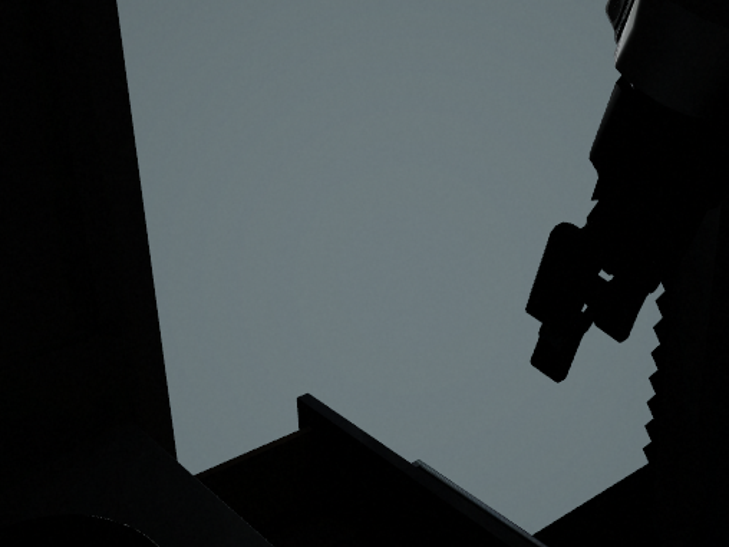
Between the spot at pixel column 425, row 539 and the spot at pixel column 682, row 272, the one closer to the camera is the spot at pixel column 425, row 539.
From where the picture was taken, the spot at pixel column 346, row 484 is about 50 in away.
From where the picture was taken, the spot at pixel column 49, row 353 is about 43 in away.
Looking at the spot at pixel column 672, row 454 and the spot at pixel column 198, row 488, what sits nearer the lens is the spot at pixel column 198, row 488.
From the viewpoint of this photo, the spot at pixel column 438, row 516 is 44 in away.
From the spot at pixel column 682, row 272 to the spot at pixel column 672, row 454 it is 14 in.
